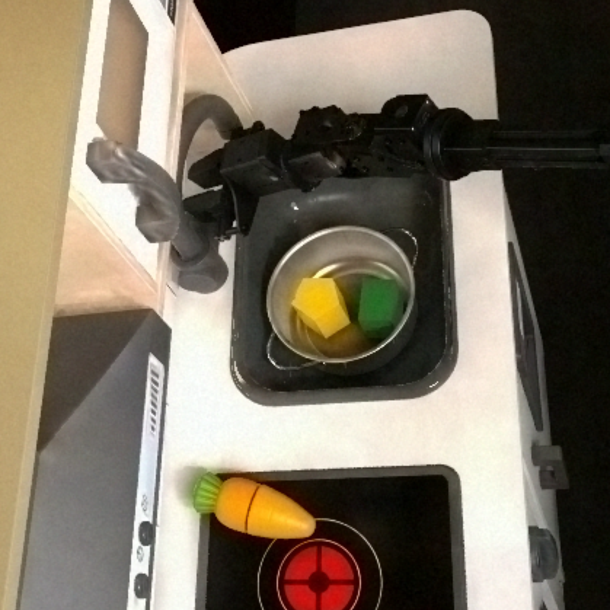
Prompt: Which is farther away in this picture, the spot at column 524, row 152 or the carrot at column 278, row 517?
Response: The carrot at column 278, row 517.

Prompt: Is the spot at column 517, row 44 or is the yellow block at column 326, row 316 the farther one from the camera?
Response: The spot at column 517, row 44.

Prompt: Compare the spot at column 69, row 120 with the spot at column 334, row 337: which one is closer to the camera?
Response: The spot at column 69, row 120.

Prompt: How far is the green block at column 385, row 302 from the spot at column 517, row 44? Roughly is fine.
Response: Roughly 84 centimetres.

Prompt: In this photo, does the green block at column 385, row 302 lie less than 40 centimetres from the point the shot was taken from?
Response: No.

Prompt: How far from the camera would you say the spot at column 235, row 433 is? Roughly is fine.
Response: Roughly 92 centimetres.

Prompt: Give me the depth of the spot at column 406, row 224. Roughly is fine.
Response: Roughly 102 centimetres.

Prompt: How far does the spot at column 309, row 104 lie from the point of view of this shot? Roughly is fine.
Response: Roughly 103 centimetres.

